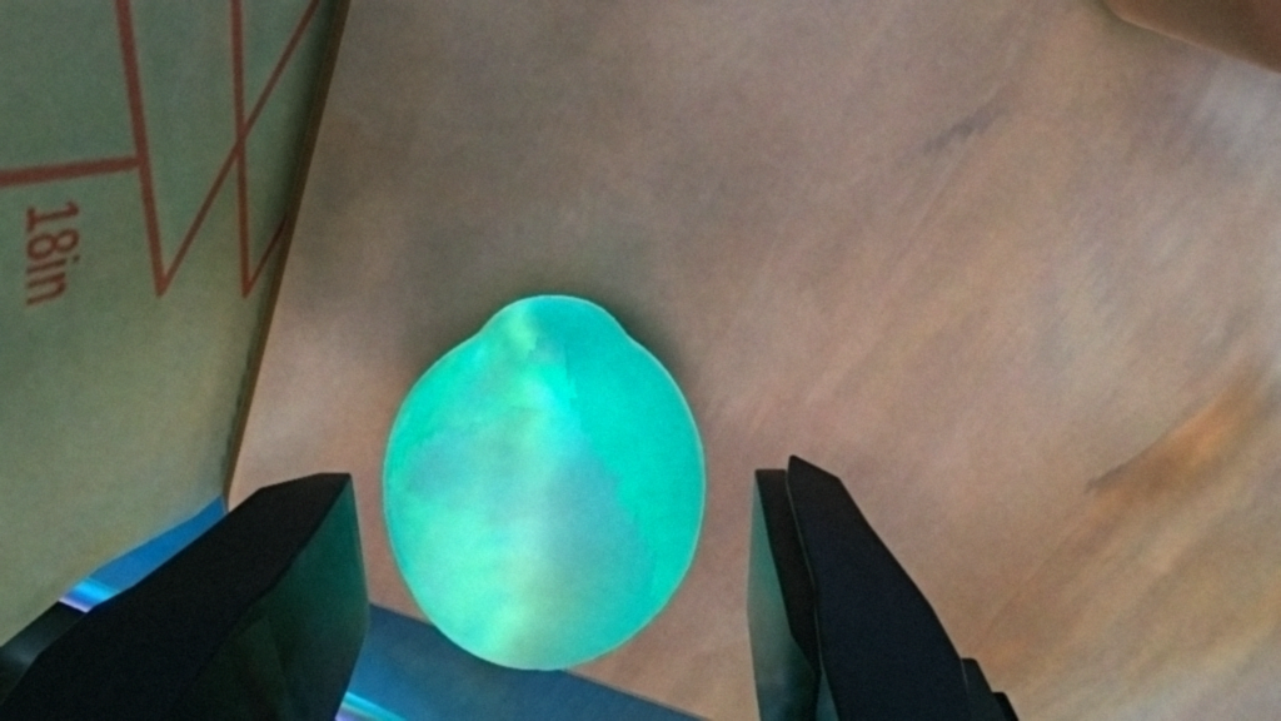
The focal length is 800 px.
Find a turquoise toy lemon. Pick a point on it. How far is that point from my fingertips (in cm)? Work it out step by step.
Where the fingertips would meet: at (555, 528), depth ≈ 11.0 cm
Turquoise toy lemon: at (544, 429), depth ≈ 10.0 cm
Ahead = object depth - fingertip depth = 10.0 - 11.0 = -1.0 cm
Right of the fingertips ≈ 0.0 cm
Down from the fingertips ≈ -1.4 cm
Distance = √(ahead² + right² + down²) = √((-1.0)² + 0.0² + (-1.4)²) = 1.7 cm
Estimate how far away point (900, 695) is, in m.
0.067
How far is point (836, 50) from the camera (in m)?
0.114
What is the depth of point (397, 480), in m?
0.109
